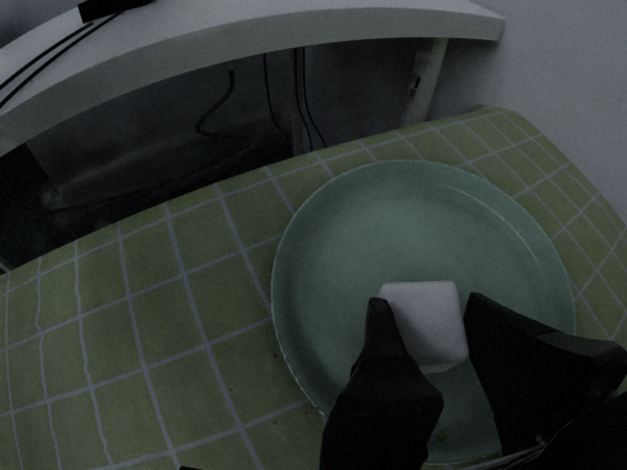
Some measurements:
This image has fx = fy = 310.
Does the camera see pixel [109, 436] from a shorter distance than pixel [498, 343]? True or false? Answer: False
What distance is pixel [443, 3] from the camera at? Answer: 26.8 cm
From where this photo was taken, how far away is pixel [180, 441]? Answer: 12.1 cm
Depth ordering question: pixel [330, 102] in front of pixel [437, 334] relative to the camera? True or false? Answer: False
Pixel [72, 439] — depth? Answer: 11.1 cm
